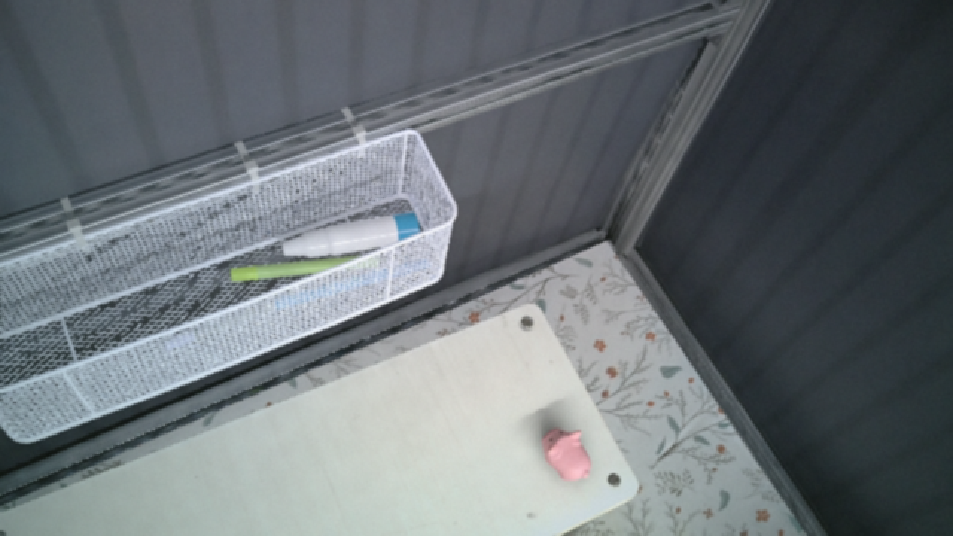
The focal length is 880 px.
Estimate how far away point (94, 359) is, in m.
0.634
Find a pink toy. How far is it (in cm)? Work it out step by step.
Position in the image: (578, 463)
Endpoints: (557, 428), (574, 480)
Apparent span = sqrt((574 - 557)**2 + (480 - 428)**2) = 55 px
Real span ~ 4.5 cm
Distance = focal length * real span / apparent span = 880 * 4.5 / 55 = 72.0 cm
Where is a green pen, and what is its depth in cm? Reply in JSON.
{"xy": [297, 267], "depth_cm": 78.5}
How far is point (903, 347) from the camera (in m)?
0.894
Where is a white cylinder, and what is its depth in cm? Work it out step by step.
Position in the image: (337, 237)
Endpoints: (283, 249), (419, 224)
Apparent span = sqrt((419 - 283)**2 + (249 - 224)**2) = 138 px
Real span ~ 12.4 cm
Distance = focal length * real span / apparent span = 880 * 12.4 / 138 = 79.1 cm
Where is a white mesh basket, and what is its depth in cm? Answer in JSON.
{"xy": [203, 319], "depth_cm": 65.9}
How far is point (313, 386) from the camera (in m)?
1.115
